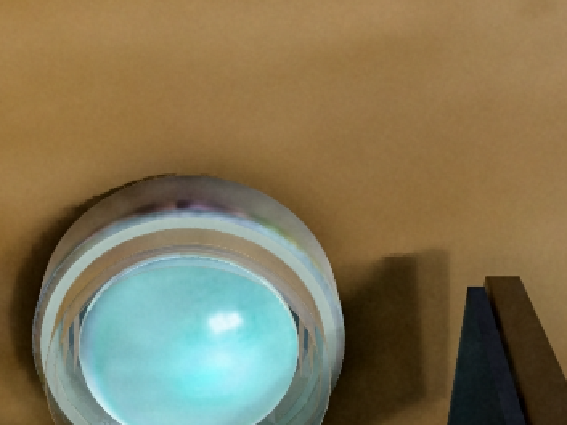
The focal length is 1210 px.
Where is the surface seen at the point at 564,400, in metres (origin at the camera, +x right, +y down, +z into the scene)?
(0.029, 0.020, 0.130)

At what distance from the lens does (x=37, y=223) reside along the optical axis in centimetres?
15.6

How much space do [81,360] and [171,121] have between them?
3.2 cm

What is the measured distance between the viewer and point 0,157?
152mm

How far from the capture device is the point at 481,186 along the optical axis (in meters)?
0.158

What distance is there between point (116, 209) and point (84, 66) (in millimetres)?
18

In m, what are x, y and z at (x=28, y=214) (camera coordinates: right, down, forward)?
(-0.033, 0.000, 0.155)

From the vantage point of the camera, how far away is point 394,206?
158mm

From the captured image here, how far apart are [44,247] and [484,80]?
0.060 m

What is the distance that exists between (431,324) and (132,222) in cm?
4.6

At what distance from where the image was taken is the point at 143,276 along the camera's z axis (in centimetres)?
14.5

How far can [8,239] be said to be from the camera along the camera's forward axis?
15.7 cm

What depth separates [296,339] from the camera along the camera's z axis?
0.151 meters

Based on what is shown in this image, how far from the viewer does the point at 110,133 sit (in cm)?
15.1

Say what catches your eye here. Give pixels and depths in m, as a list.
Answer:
- mint green pot (246, 360): 0.146 m
